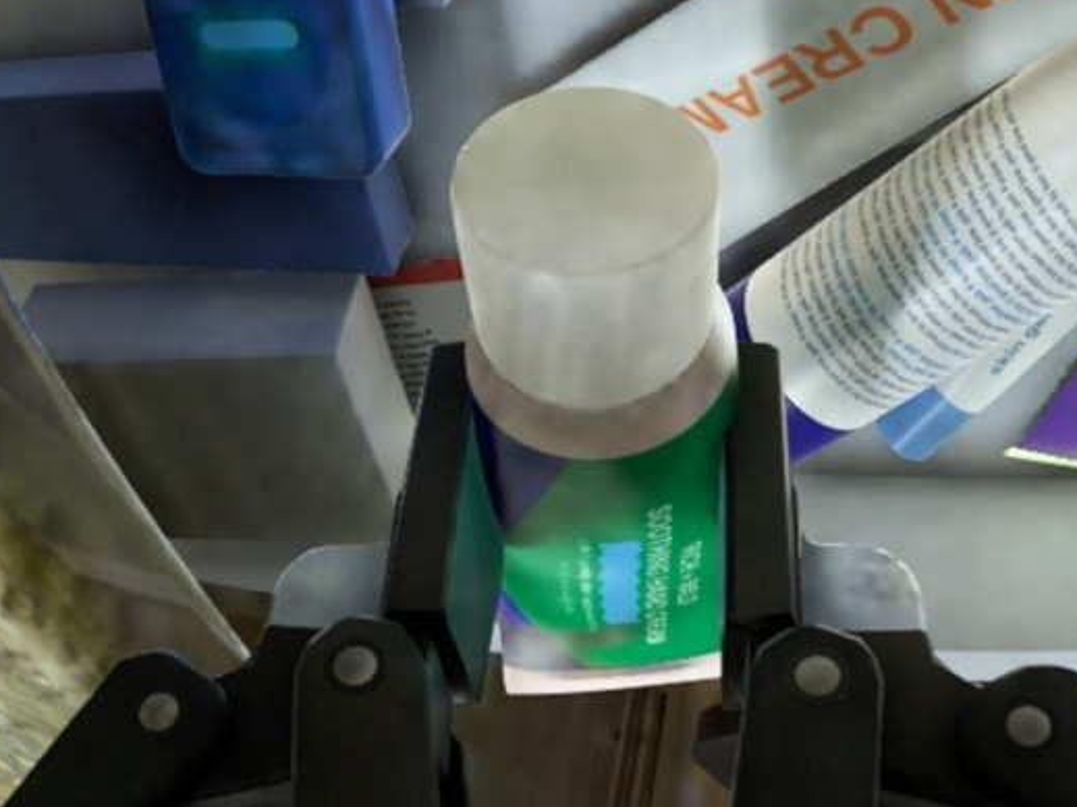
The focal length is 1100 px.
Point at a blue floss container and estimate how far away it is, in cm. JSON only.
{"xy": [324, 67], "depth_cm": 17.4}
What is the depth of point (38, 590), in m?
0.133
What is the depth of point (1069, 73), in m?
0.165
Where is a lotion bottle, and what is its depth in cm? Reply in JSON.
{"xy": [845, 310], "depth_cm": 19.1}
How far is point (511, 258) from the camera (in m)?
0.085
